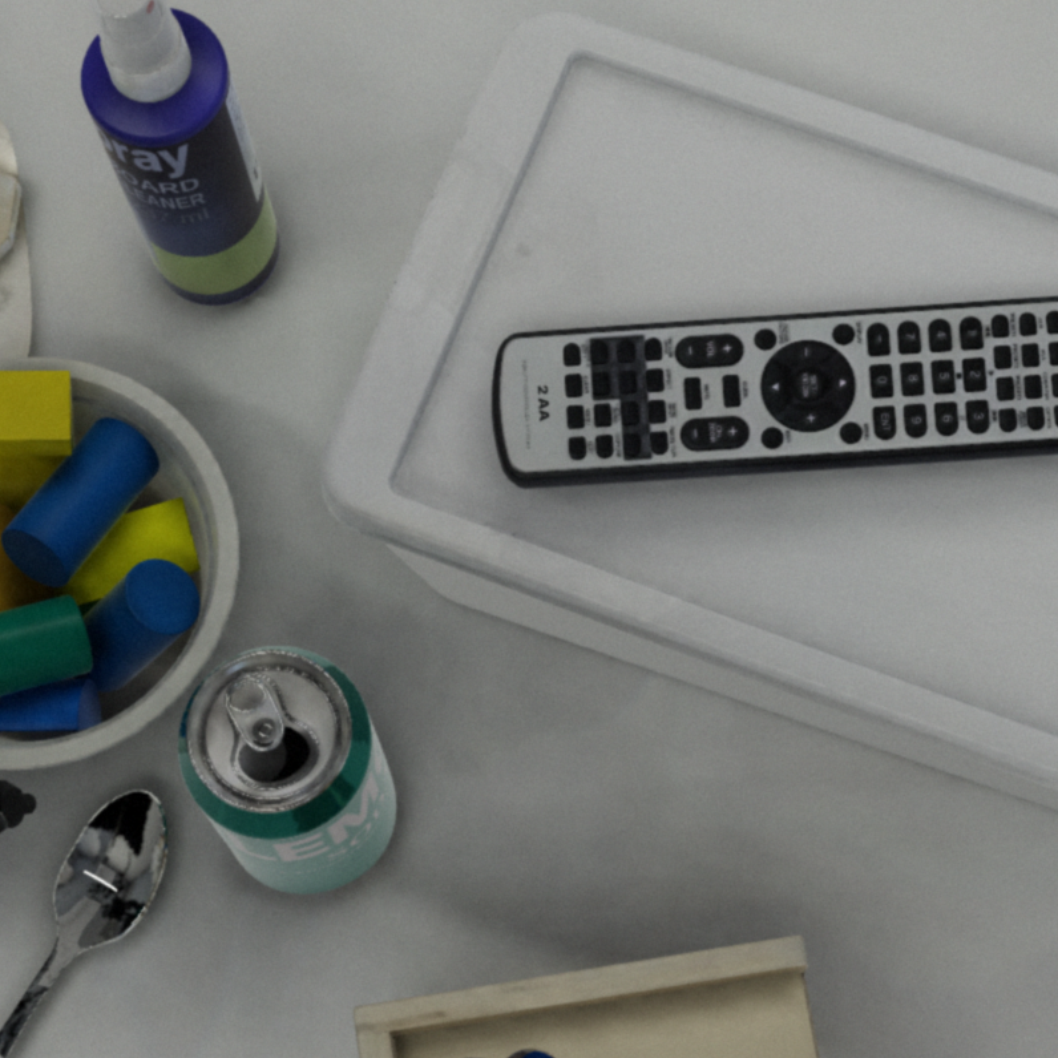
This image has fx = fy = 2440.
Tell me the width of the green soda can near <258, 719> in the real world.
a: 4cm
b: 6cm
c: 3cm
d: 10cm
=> b
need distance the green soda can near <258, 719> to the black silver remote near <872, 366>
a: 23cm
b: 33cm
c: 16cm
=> a
